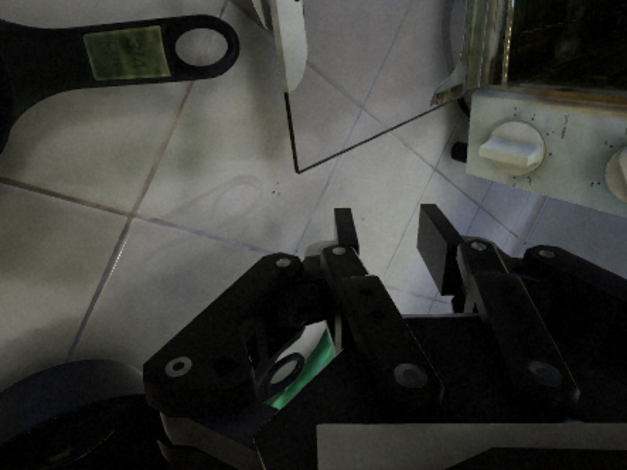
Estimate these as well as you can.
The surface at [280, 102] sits 9.6 cm from the gripper's fingertips.
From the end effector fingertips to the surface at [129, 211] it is 12.0 cm.
